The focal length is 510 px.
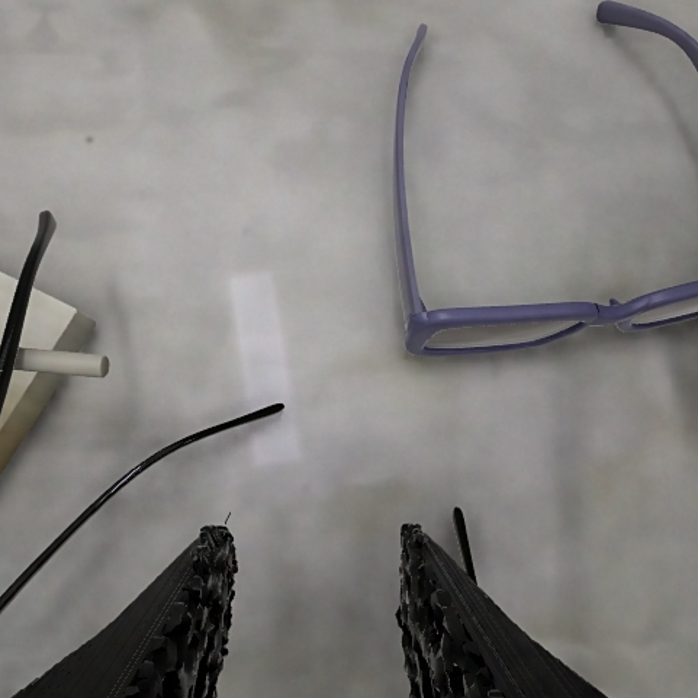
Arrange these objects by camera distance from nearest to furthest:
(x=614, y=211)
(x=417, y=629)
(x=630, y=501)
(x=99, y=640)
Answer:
(x=99, y=640), (x=417, y=629), (x=630, y=501), (x=614, y=211)

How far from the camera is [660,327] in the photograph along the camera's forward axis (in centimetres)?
21.5

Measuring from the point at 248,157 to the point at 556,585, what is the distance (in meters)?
0.208

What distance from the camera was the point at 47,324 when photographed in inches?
6.96

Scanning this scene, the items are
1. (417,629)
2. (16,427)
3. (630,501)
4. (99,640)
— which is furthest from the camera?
(630,501)

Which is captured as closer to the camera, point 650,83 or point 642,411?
point 642,411

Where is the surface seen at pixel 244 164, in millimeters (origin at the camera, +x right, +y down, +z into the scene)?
(-45, -77, 216)

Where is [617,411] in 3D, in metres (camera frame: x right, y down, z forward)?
(0.104, 0.025, 0.206)

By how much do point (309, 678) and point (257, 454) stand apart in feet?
0.265

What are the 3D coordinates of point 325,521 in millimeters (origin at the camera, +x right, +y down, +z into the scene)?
(-9, 65, 188)

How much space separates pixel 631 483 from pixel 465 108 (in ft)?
0.554

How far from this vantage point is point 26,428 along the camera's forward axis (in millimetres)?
183

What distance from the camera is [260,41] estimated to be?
22.9 cm

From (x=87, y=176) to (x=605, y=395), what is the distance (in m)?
0.228

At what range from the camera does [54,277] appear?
0.654 ft

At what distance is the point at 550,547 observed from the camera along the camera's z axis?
193 millimetres

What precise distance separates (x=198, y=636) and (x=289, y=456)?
0.122m

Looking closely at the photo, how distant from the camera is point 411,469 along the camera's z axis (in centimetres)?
19.5

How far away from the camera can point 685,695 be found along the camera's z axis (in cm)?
18.6

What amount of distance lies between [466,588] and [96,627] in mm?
161

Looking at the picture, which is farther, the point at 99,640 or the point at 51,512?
the point at 51,512

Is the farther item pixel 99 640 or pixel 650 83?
pixel 650 83

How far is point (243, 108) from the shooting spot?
22.2cm
